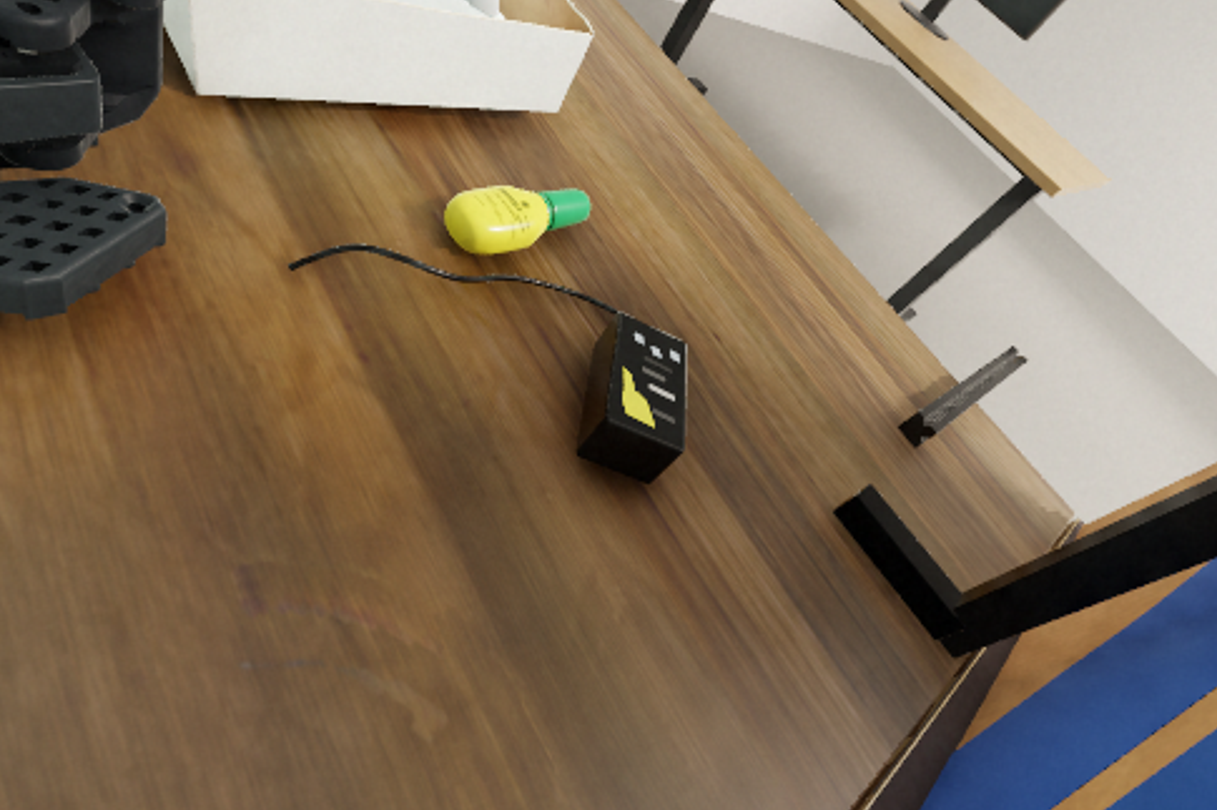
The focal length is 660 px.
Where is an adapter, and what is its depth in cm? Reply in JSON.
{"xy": [633, 422], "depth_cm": 29.9}
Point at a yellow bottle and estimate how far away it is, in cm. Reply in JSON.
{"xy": [510, 224], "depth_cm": 35.7}
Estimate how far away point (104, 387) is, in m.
0.230
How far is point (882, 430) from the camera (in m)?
0.463
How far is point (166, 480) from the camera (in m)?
0.222
